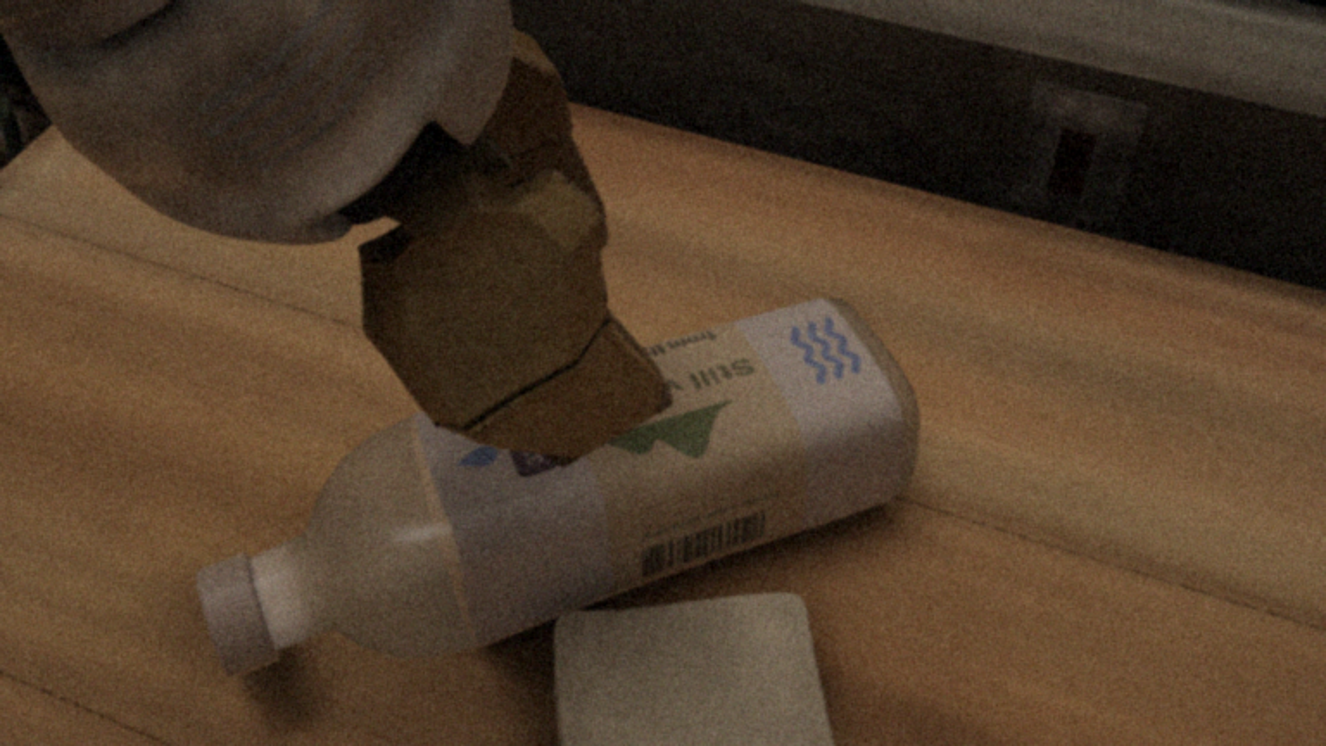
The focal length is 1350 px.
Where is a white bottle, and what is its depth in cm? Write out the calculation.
Position in the image: (663, 489)
Opposite edges: (257, 593), (906, 377)
Size in the image = sqrt((906 - 257)**2 + (593 - 377)**2) = 684 px
Physical size ~ 19.4 cm
Depth = focal length * physical size / size in the image = 1350 * 19.4 / 684 = 38.3 cm
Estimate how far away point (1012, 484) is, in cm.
43.8
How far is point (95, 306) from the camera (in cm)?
48.6
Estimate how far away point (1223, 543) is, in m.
0.424
